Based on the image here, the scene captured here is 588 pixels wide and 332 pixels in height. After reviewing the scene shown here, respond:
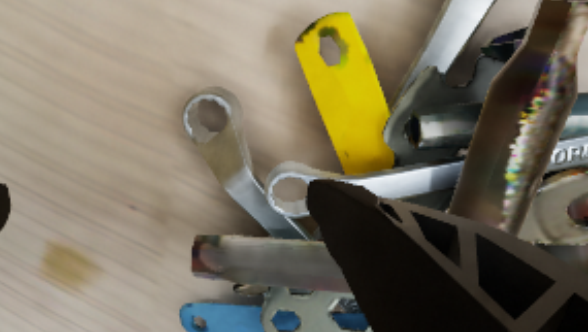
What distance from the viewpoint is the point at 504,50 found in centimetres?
18.8

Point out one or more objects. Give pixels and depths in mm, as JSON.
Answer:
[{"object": "rusty open end wrench", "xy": [558, 188], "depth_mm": 193}, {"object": "brown tube spanner", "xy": [549, 67], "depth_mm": 146}, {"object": "short tube spanner", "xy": [291, 273], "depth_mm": 180}, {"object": "multi hole flat spanner", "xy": [306, 310], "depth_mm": 205}]

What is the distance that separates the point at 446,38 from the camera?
0.19m

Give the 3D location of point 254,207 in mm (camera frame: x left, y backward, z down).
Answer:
(20, -193, 17)

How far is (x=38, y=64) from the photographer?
0.20 meters

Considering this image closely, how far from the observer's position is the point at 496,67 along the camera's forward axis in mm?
183

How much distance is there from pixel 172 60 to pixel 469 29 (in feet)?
0.38

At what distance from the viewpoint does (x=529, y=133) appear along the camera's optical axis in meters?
0.15

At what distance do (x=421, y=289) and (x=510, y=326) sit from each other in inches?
0.63

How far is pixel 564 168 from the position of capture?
0.627 ft

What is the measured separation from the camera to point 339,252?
0.11 metres

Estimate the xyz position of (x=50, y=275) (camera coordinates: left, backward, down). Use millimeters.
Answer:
(145, -240, 65)

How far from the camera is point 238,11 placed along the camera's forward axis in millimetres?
200

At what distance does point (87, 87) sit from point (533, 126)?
0.583 ft
